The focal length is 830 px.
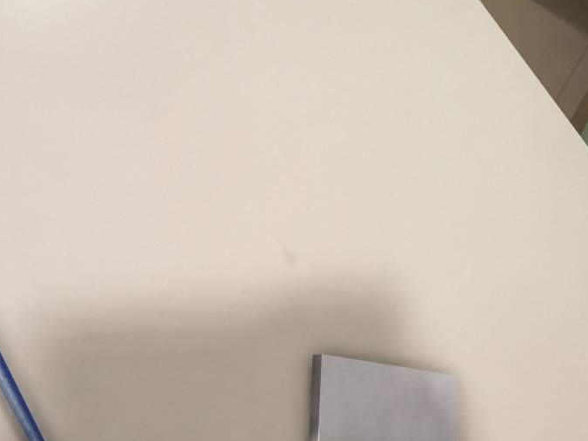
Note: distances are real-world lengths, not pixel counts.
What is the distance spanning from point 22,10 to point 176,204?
117mm

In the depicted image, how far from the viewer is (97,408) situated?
0.367 meters

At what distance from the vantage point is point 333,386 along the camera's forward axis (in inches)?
16.96

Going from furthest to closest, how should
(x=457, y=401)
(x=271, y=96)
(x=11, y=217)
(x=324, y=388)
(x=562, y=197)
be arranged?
1. (x=562, y=197)
2. (x=457, y=401)
3. (x=271, y=96)
4. (x=324, y=388)
5. (x=11, y=217)

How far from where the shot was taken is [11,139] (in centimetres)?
36.9

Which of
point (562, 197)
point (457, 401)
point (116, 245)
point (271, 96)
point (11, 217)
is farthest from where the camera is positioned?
point (562, 197)

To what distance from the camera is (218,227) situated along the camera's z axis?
0.421 m

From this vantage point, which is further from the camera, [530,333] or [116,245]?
[530,333]

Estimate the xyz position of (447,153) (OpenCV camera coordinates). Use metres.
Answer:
(0.098, -0.043, 0.527)

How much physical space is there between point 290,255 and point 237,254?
0.108ft

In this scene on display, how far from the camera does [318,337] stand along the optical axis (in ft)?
1.452

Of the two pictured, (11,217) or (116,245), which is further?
(116,245)

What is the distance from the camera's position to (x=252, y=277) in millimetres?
426

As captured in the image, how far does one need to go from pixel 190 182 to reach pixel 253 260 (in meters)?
0.052

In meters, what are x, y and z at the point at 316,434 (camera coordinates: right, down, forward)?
(0.011, 0.109, 0.421)

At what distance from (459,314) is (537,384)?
0.253ft

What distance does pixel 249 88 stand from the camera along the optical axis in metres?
0.449

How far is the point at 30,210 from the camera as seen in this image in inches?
14.45

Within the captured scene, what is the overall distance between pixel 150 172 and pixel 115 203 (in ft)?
0.083

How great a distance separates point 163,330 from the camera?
0.392 m

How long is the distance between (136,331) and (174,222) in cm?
5.8

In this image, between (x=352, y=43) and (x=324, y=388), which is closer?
(x=324, y=388)

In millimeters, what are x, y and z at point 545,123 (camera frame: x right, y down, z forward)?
(179, -69, 590)
